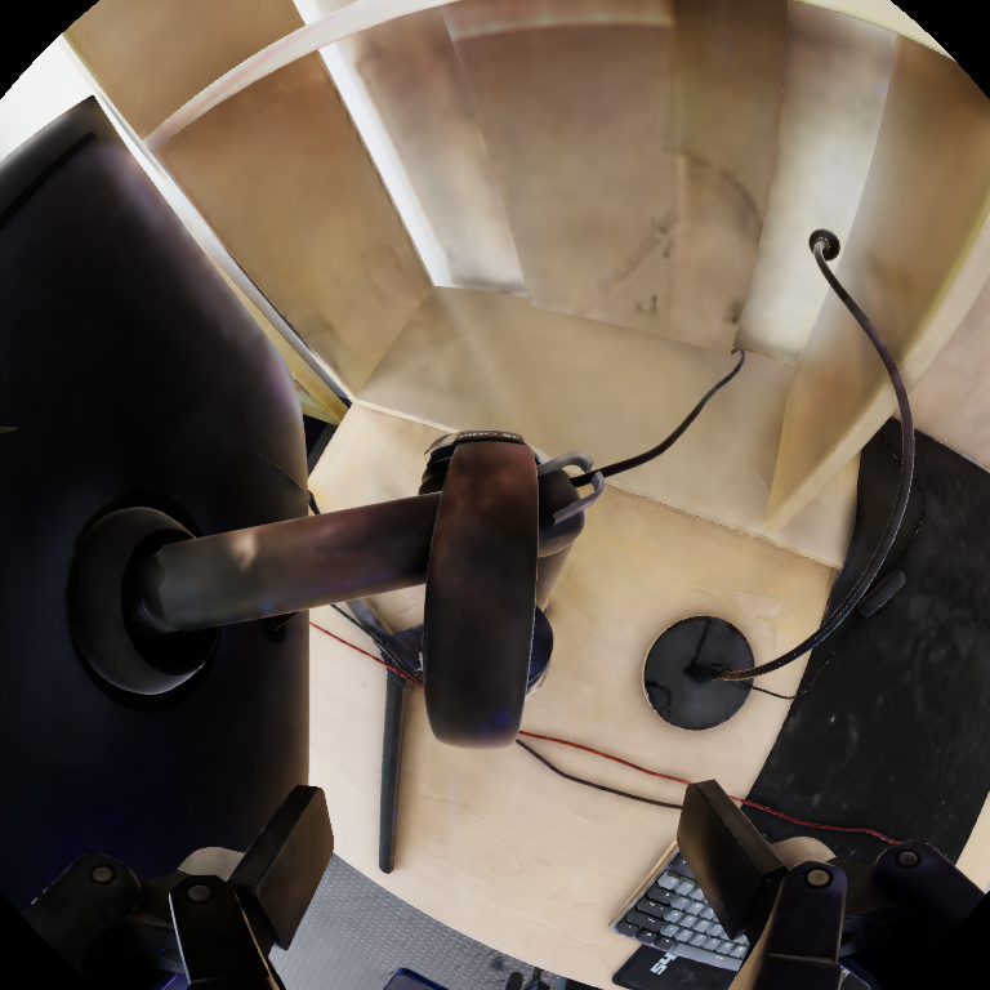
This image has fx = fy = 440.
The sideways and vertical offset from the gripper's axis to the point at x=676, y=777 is 18.2 cm to the right and 20.0 cm down.
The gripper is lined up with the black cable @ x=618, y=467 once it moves 6.6 cm to the right and 10.0 cm up.
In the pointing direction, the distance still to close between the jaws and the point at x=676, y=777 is 27.0 cm.
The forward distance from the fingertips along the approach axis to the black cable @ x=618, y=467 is 14.0 cm.
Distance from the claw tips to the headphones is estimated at 9.5 cm.
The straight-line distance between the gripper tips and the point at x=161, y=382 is 27.8 cm.
